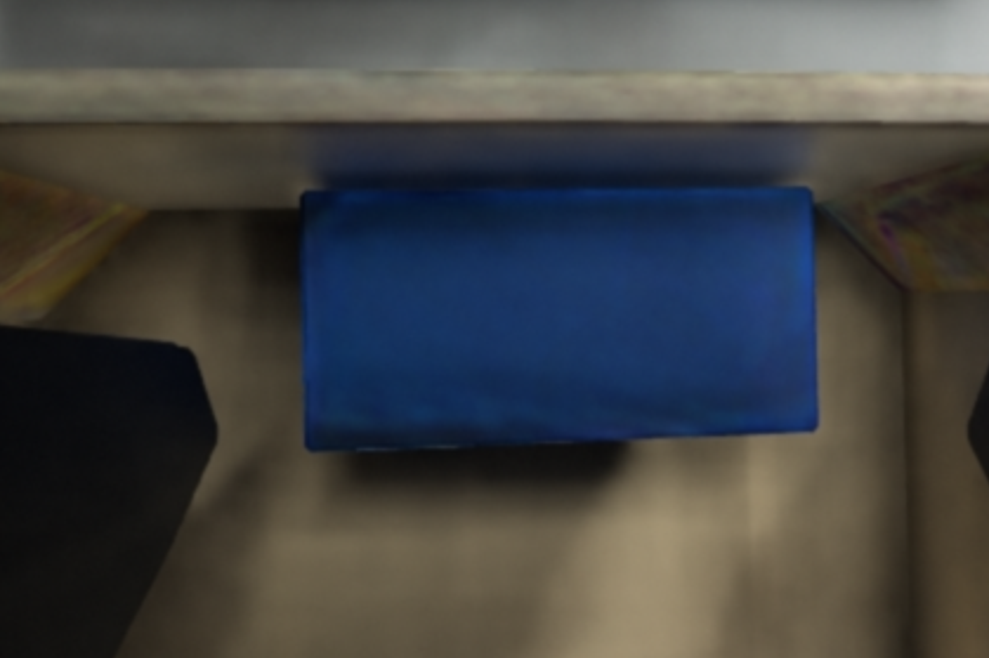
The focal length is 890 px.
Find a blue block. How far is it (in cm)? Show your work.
Pixel: (454, 345)
Opposite edges: (302, 321), (816, 309)
Size in the image = sqrt((816 - 302)^2 + (321 - 309)^2) = 514 px
True size: about 5.8 cm
Depth = focal length * true size / size in the image = 890 * 5.8 / 514 = 10.0 cm
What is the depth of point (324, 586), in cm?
12.3
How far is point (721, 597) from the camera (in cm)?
13.0
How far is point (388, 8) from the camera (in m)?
0.130
